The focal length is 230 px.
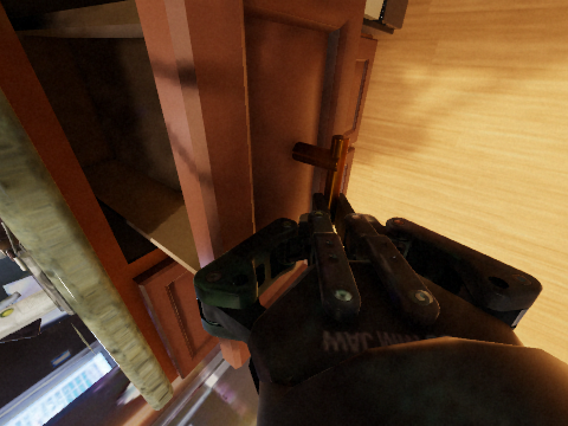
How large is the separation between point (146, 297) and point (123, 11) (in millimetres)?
309

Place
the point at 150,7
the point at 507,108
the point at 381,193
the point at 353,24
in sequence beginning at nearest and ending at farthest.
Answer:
the point at 150,7 → the point at 353,24 → the point at 507,108 → the point at 381,193

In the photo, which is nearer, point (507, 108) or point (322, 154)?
point (322, 154)

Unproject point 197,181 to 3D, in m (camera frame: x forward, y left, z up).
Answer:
(0.103, 0.038, 0.014)

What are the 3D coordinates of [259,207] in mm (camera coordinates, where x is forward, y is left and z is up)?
(154, 16, 4)

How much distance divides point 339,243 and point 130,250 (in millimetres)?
323

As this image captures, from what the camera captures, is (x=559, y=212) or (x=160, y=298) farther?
(x=559, y=212)

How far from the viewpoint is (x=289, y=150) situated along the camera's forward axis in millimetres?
146

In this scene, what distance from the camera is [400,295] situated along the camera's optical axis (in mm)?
74

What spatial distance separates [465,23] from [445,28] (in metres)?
0.04

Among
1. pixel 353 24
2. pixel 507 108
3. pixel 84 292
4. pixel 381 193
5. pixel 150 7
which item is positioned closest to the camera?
pixel 150 7

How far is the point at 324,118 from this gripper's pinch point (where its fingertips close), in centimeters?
6.6

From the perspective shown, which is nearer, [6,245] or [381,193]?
[6,245]

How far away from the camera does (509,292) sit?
79mm

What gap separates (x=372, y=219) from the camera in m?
0.14

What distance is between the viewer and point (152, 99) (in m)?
0.32

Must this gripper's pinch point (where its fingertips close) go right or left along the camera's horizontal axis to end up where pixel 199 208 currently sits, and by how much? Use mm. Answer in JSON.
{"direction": "left", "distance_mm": 72}

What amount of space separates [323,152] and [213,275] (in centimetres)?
9.4

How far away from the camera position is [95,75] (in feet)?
1.27

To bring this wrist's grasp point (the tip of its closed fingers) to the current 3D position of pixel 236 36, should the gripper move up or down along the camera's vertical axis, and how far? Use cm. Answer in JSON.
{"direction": "up", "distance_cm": 6.0}

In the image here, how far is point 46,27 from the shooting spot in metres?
0.20

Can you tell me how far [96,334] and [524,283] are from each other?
0.36 meters

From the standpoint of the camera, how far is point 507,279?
85 millimetres

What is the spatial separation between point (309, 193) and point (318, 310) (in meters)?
0.15

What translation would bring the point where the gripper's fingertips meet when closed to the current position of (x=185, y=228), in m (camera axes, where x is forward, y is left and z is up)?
(0.140, 0.163, -0.027)

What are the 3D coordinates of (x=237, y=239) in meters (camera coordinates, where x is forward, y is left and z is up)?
(0.133, 0.027, -0.015)

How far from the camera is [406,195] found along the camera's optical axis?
2.903 feet
